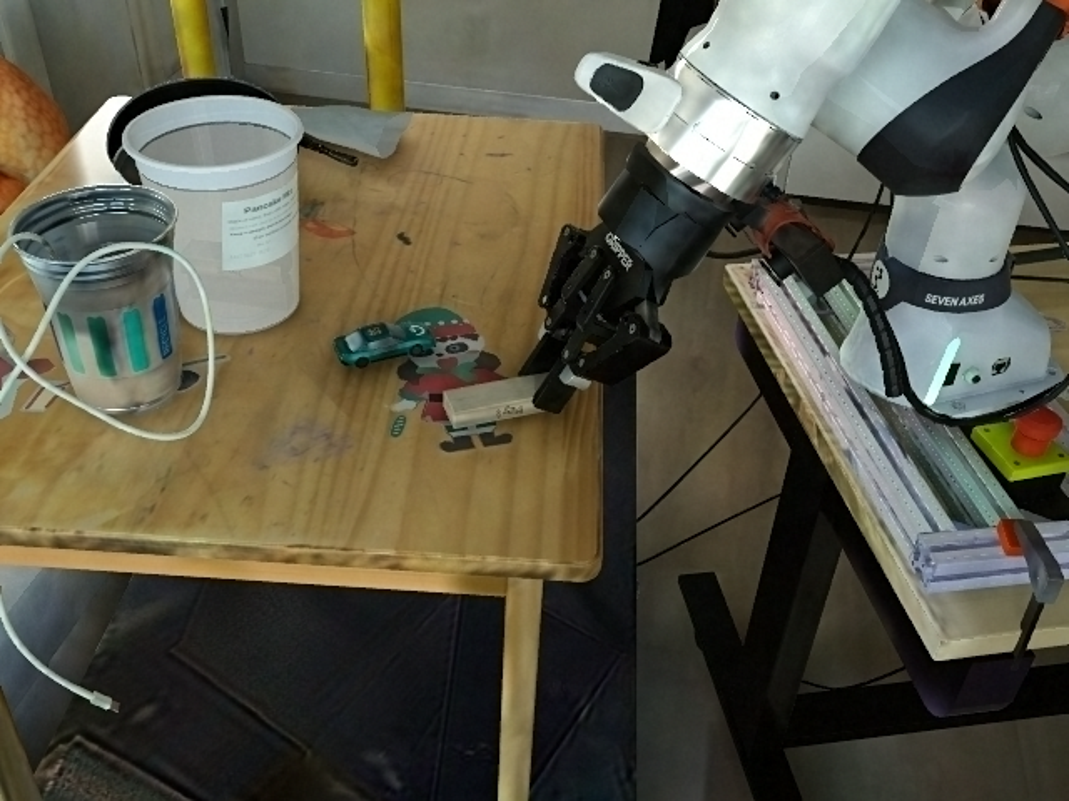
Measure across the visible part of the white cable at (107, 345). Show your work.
Physical size ≈ 10.0 cm
Edges: (107, 246), (107, 422)
Size in pixels = 422 - 246 = 176 px
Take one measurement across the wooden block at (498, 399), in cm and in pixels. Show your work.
Physical size ≈ 5.9 cm
Edges: (445, 410), (534, 393)
Size in pixels = √((534 - 445)² + (410 - 393)²) = 91 px
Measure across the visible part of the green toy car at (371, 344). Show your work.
Physical size ≈ 7.0 cm
Edges: (335, 352), (431, 332)
Size in pixels = √((431 - 335)² + (352 - 332)²) = 98 px
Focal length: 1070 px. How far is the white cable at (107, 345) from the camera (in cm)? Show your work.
Depth = focal length × physical size / size in pixels = 1070 × 10.0 / 176 = 60.8 cm
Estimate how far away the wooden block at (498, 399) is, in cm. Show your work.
Depth = focal length × physical size / size in pixels = 1070 × 5.9 / 91 = 69.4 cm
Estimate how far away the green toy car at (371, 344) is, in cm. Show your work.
Depth = focal length × physical size / size in pixels = 1070 × 7.0 / 98 = 76.4 cm
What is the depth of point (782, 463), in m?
2.11
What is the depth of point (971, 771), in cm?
157.9
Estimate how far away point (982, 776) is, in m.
1.57
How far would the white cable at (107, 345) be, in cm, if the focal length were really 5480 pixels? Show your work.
Depth = focal length × physical size / size in pixels = 5480 × 10.0 / 176 = 311.4 cm
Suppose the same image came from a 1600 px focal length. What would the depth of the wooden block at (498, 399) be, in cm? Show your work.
Depth = focal length × physical size / size in pixels = 1600 × 5.9 / 91 = 103.7 cm
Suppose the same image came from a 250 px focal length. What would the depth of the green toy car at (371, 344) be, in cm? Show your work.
Depth = focal length × physical size / size in pixels = 250 × 7.0 / 98 = 17.9 cm
